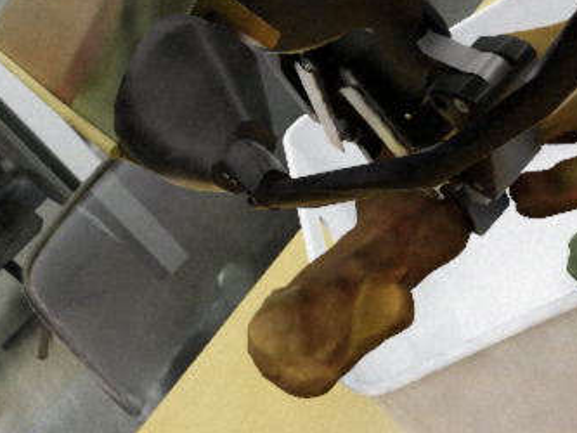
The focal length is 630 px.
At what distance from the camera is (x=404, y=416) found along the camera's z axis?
0.323 metres

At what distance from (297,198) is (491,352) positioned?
0.230m

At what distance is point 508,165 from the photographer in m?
0.219

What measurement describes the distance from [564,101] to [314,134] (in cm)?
47.3

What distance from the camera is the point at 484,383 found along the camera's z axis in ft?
1.030

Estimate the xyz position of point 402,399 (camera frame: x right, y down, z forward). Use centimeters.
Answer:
(5.5, 8.8, 31.0)

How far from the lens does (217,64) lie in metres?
0.111

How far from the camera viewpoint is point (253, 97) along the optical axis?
11.2 cm

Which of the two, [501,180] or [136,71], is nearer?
[136,71]

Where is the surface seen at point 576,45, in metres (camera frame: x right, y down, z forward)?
(0.025, -0.015, 0.054)

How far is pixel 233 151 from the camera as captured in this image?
10.4 cm

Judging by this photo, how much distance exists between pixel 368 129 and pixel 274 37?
170 millimetres

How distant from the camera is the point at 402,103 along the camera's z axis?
0.753 ft

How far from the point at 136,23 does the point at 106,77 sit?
13mm

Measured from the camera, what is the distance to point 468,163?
7.1 centimetres

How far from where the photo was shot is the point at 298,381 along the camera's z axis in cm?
26.2

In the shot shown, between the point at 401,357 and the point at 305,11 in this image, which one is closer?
the point at 305,11

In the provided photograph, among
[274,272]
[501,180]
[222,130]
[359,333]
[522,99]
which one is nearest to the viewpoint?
[522,99]

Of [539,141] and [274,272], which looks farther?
[274,272]

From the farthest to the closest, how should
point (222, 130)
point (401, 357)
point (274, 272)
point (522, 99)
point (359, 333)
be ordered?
point (274, 272), point (401, 357), point (359, 333), point (222, 130), point (522, 99)

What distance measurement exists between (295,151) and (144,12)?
37.9 centimetres

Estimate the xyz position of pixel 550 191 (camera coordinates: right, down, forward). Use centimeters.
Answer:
(10.6, -1.0, 25.7)

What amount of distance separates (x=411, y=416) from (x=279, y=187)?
0.257 m
